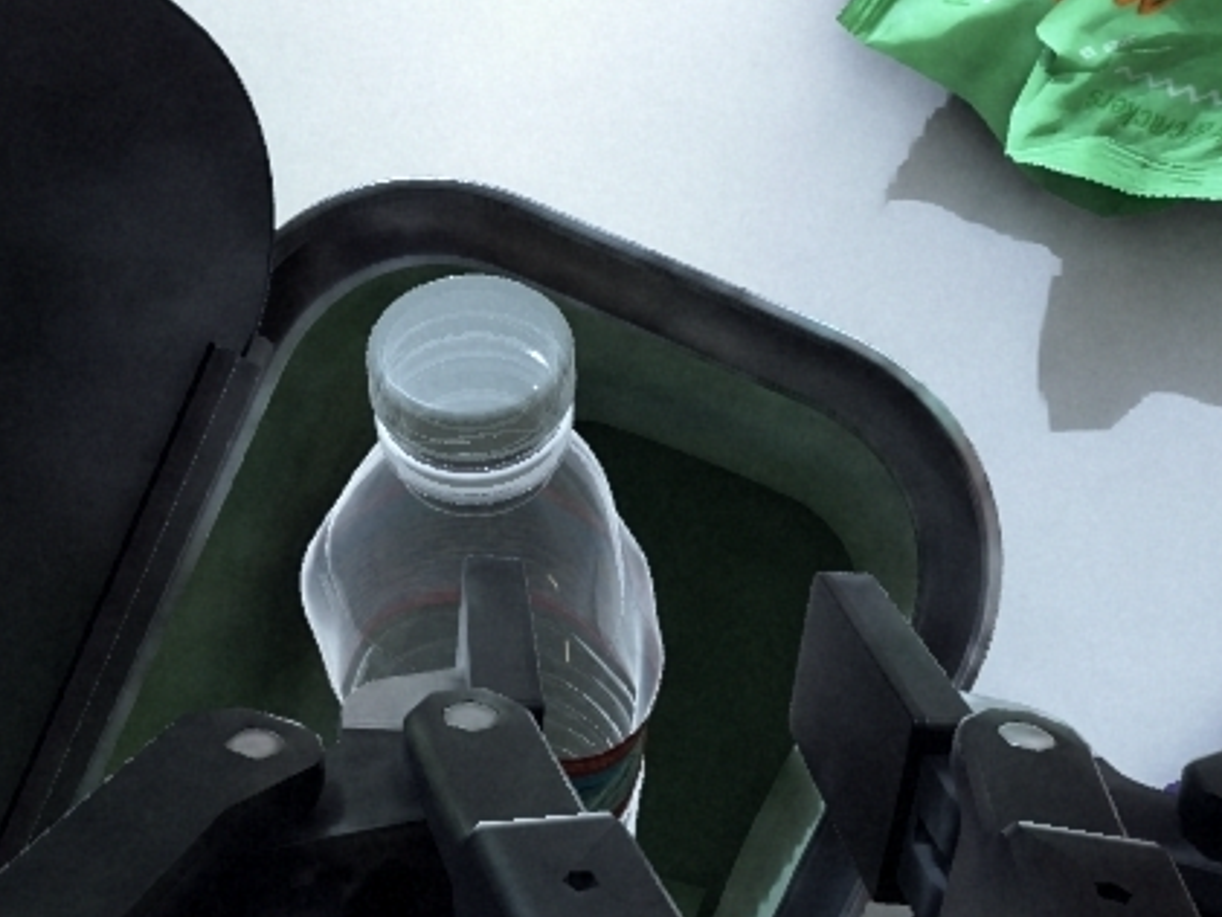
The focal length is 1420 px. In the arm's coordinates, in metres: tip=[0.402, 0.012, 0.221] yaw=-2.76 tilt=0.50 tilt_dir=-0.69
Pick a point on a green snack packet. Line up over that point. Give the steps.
Green snack packet: pixel (1179, 21)
Spot straight below the gripper: (711, 639)
Error right in the picture ~ 0.107 m
Error up in the picture ~ 0.157 m
Picture right, in the arm's axes = (cos(yaw), sin(yaw)) = (cos(-2.76), sin(-2.76)) = (-0.928, -0.372)
Picture up, in the arm's axes = (-sin(yaw), cos(yaw)) = (0.372, -0.928)
Move = error right * picture right + error up * picture up = 0.107 * (-0.928, -0.372) + 0.157 * (0.372, -0.928) = (-0.041, -0.186) m
Target = tip + move = (0.402, 0.012) + (-0.041, -0.186) = (0.361, -0.174) m
Distance to move = sqrt((-0.041)**2 + (-0.186)**2) = 0.190 m
Already lined up (within 0.02 m)? 0.190 >= 0.02, so no
